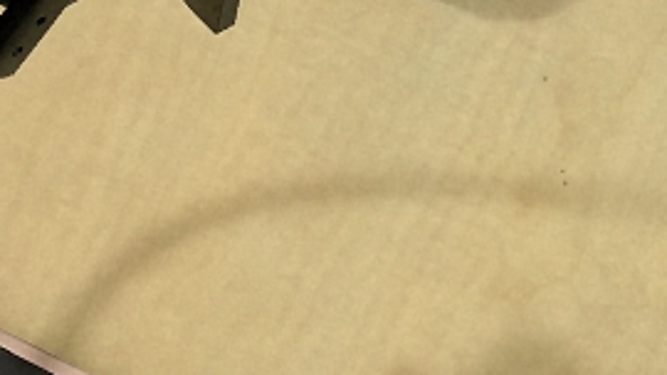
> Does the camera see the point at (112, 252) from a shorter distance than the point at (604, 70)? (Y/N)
Y.
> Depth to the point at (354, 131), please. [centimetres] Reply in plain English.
58.7 cm.
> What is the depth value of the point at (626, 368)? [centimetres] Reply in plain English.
Around 54.9 cm.
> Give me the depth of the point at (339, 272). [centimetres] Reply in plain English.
It's about 55.2 cm away.
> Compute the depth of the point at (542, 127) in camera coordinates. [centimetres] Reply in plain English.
That's 60.3 cm.
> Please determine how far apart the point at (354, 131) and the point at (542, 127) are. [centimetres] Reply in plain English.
I'd say 8.1 cm.
